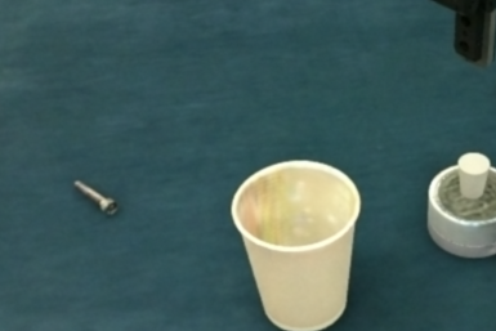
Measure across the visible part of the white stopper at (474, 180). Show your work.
Physical span ≈ 3.0 cm
Edges: (474, 153), (474, 198)
Apparent span = 198 − 153 = 45 px
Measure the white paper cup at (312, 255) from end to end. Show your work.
Physical span ≈ 10.5 cm
Edges: (281, 163), (335, 320)
Apparent span = √((335 − 281)² + (320 − 163)²) = 166 px
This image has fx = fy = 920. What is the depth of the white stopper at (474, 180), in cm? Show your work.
Depth = focal length × physical span ÷ apparent span = 920 × 3.0 ÷ 45 = 61.3 cm
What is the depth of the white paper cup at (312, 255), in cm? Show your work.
Depth = focal length × physical span ÷ apparent span = 920 × 10.5 ÷ 166 = 58.2 cm
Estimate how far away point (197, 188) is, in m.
0.68
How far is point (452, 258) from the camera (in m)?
0.62
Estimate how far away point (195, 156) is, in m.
0.71
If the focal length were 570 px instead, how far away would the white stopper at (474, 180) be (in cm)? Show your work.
Depth = focal length × physical span ÷ apparent span = 570 × 3.0 ÷ 45 = 38.0 cm
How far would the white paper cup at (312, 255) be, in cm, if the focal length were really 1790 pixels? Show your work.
Depth = focal length × physical span ÷ apparent span = 1790 × 10.5 ÷ 166 = 113.2 cm
